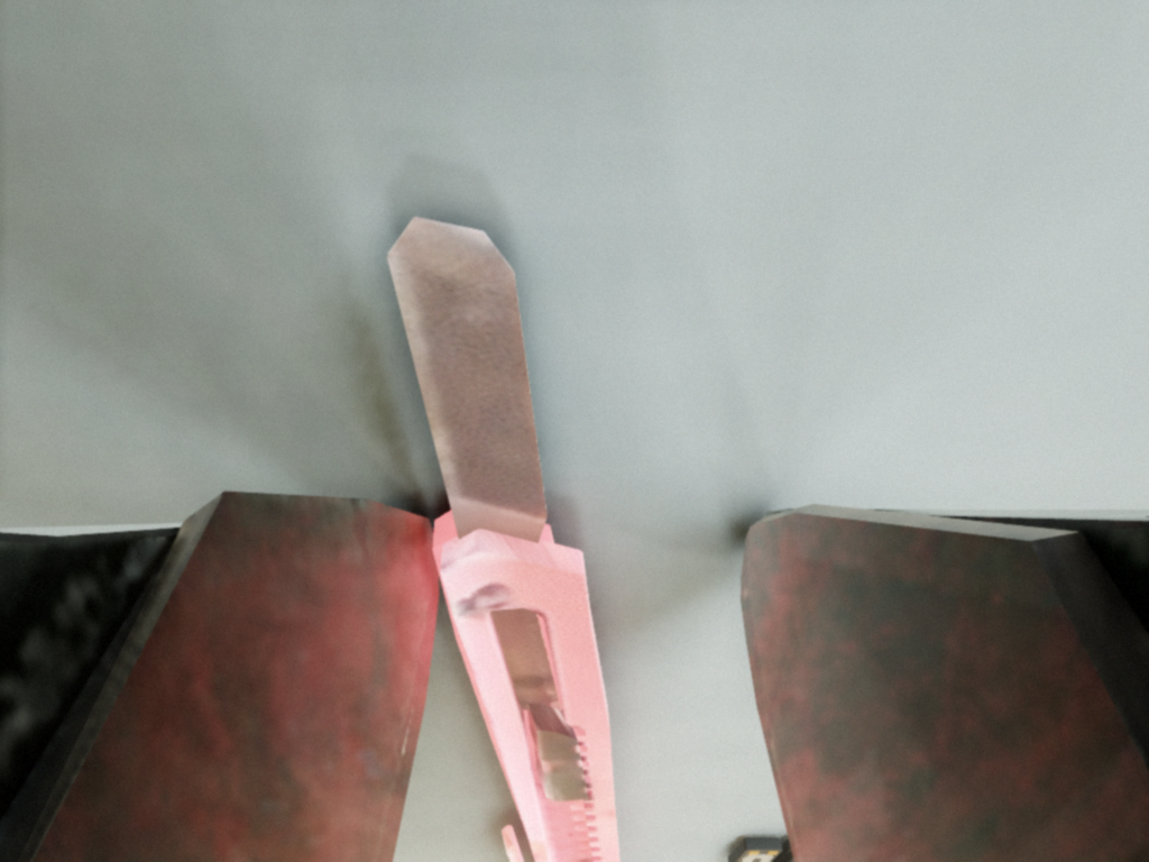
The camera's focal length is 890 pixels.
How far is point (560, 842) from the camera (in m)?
0.157
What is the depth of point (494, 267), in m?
0.063
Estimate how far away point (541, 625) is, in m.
0.101
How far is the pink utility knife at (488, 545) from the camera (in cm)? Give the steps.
True span: about 1.2 cm
Edge pixels: (435, 559), (551, 530)
Apparent span = sqrt((551 - 435)^2 + (559 - 530)^2) = 120 px
Depth = focal length * true span / apparent span = 890 * 1.2 / 120 = 8.9 cm
